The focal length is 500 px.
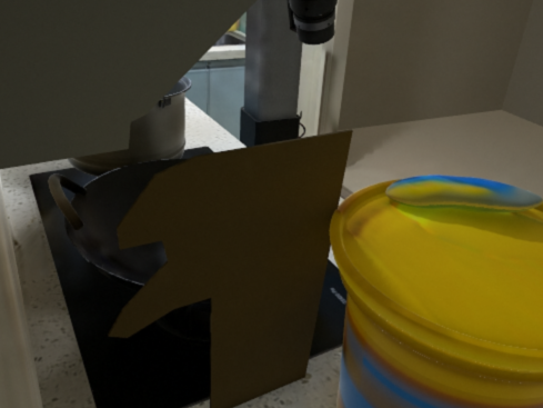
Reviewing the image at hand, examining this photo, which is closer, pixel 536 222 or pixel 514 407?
pixel 514 407

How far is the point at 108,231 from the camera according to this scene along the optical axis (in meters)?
0.726

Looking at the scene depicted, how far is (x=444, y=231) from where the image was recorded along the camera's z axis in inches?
20.25

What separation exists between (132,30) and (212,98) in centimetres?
216.6

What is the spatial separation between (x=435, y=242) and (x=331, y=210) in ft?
0.357

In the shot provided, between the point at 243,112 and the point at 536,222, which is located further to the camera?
the point at 243,112

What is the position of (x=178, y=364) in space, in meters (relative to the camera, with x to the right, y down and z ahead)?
(-0.124, 0.212, 0.659)

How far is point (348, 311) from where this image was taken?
0.520 m

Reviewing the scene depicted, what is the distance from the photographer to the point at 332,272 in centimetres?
85.0

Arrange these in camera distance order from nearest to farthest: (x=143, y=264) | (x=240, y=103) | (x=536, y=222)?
(x=536, y=222) → (x=143, y=264) → (x=240, y=103)

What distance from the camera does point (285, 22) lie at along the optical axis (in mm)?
1450

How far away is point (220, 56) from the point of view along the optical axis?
2333mm

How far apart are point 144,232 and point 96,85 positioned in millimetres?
145

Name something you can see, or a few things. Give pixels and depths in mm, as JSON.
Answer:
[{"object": "flat brown panel", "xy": [275, 217], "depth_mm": 490}, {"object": "oval disc", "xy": [432, 189], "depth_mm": 549}]

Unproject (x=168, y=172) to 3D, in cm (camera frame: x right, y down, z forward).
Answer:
(-8.4, -2.5, 40.6)

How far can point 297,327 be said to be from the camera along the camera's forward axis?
23.48 inches

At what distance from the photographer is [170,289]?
1.535 feet

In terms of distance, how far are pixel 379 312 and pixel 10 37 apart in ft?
1.076
